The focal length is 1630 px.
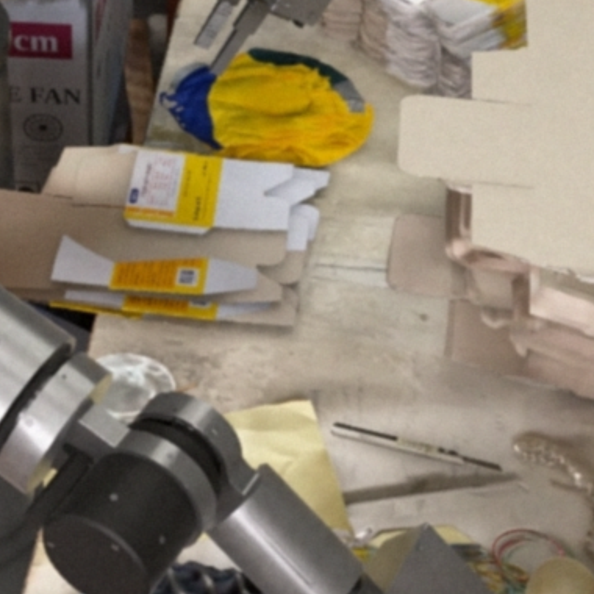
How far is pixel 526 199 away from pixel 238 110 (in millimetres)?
376

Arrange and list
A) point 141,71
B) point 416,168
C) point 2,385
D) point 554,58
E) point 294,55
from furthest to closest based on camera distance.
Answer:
1. point 141,71
2. point 294,55
3. point 554,58
4. point 416,168
5. point 2,385

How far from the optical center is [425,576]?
3.092 feet

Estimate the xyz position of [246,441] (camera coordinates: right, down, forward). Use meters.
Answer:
(-0.036, 0.103, 1.167)

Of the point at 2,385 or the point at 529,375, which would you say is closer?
the point at 2,385

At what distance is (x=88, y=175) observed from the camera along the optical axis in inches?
53.56

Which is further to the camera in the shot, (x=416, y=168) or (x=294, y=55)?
(x=294, y=55)

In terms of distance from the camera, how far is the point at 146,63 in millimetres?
2329

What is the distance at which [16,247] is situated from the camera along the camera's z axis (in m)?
1.29

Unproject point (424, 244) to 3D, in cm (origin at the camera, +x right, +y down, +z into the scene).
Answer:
(10.5, -4.3, 134.4)

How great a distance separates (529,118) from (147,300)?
0.32m

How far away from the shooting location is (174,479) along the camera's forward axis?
33.33 inches

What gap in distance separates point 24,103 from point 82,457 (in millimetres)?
1030

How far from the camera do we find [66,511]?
82.6cm

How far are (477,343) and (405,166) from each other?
0.16 meters

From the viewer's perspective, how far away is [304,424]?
1.18 metres

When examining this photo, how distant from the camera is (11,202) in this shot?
4.384ft

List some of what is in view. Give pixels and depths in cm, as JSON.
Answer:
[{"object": "flattened cardboard box", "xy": [171, 236], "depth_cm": 131.0}, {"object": "cardboard box blank", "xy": [571, 160], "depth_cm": 120.0}]
